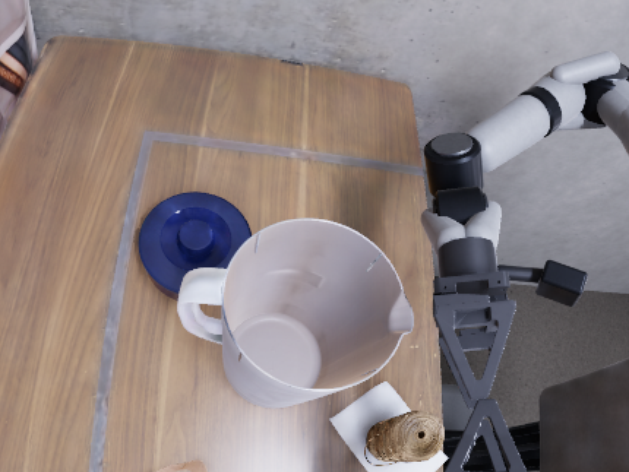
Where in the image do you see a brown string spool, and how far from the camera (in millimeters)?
[383,443], 553 millimeters

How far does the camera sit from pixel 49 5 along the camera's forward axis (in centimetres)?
75.4

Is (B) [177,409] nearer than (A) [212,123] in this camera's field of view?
Yes

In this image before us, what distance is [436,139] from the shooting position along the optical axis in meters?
0.519

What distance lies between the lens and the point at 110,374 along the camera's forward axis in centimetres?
58.5

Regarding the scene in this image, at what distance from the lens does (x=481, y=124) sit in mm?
529

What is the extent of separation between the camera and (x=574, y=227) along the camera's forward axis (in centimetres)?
145.3

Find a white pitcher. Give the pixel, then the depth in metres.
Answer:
[319,284], 0.565 metres

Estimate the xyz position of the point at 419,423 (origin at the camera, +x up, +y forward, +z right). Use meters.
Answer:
(-0.220, 0.538, 0.124)

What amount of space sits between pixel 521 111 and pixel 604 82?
0.146m

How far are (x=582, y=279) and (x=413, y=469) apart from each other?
0.380 m

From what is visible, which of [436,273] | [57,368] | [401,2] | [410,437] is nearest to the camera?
[410,437]

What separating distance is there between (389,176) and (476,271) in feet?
1.449

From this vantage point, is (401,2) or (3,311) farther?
(401,2)

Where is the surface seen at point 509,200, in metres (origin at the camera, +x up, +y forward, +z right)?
(0.096, 1.328, 0.564)

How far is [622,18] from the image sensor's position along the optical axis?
751 mm

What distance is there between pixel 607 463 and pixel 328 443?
37.9cm

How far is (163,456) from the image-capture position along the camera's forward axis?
0.556m

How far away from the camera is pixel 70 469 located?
0.516 metres
